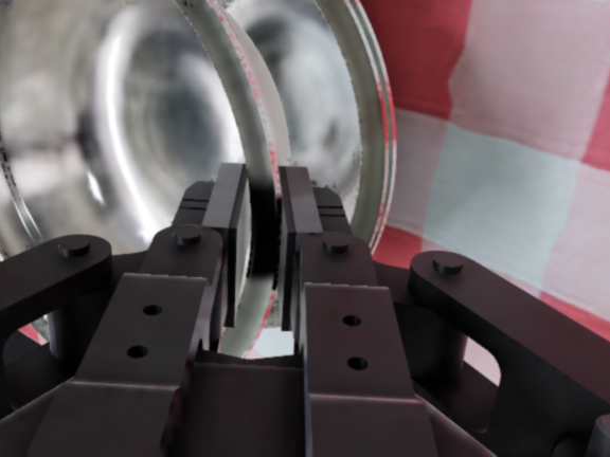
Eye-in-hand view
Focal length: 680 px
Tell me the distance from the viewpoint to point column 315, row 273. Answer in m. Estimated at 0.110 m.
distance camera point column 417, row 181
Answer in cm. Point column 417, row 181 sits about 22.1 cm away.
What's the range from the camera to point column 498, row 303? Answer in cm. Roughly 10.5 cm.
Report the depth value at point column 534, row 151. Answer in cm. Roughly 19.4 cm.
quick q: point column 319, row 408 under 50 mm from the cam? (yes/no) No
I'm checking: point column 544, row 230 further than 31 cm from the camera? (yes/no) No
